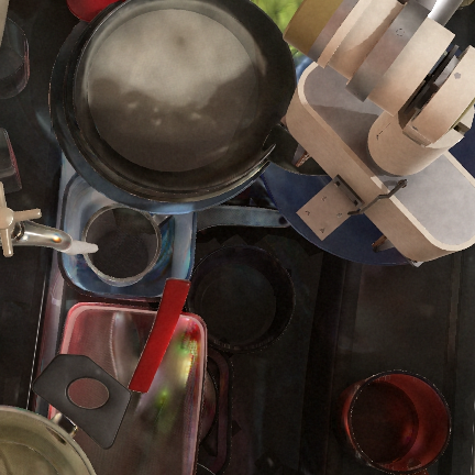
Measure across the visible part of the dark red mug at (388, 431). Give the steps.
Actual span ≈ 8.8 cm
Edges: (376, 468), (409, 371)
Apparent span = √((409 - 376)² + (468 - 371)²) = 102 px
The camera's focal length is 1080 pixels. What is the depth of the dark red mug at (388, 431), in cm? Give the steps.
Distance = focal length · actual span / apparent span = 1080 · 8.8 / 102 = 93.2 cm
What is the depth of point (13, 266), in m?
1.074
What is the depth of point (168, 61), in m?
1.008
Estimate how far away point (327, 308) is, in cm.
110.5
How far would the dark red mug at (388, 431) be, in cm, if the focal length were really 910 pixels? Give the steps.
Distance = focal length · actual span / apparent span = 910 · 8.8 / 102 = 78.5 cm
